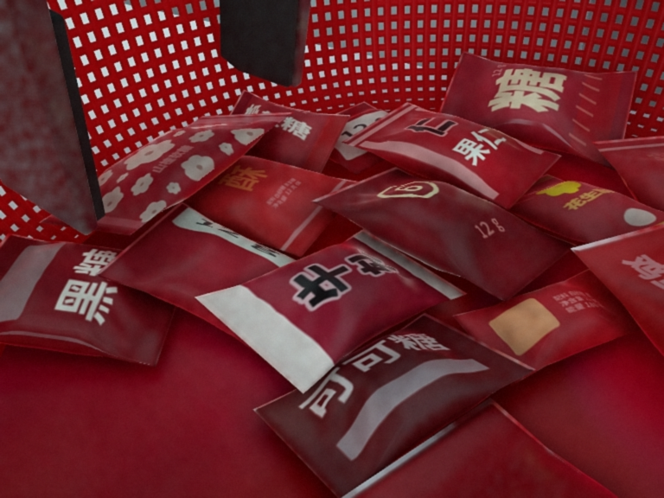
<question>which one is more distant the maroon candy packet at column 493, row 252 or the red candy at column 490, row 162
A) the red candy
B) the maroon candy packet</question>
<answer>A</answer>
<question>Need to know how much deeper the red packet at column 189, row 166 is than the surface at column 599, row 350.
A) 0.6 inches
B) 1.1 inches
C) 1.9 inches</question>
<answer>B</answer>
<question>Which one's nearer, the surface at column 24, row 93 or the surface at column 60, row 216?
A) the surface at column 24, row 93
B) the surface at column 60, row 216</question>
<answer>A</answer>
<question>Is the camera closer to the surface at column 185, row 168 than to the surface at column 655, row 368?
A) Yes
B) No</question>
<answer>B</answer>
